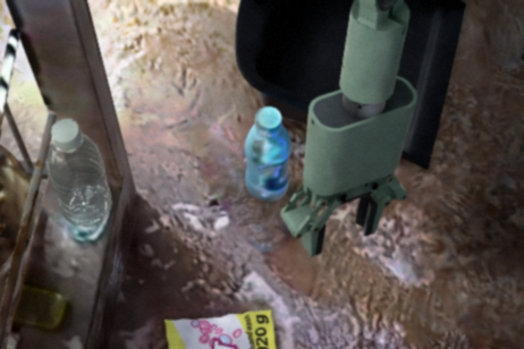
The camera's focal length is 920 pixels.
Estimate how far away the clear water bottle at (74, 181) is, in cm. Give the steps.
Real span ≈ 5.8 cm
Opposite edges: (53, 187), (105, 175)
Apparent span = √((105 - 53)² + (187 - 175)²) = 53 px
Depth = focal length · real span / apparent span = 920 · 5.8 / 53 = 100.7 cm
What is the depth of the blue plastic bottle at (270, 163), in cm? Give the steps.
Real span ≈ 5.2 cm
Opposite edges: (247, 163), (289, 163)
Apparent span = 289 - 247 = 42 px
Depth = focal length · real span / apparent span = 920 · 5.2 / 42 = 113.9 cm
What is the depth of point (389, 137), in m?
0.829
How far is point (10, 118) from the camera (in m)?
1.076
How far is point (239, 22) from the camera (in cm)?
121.0
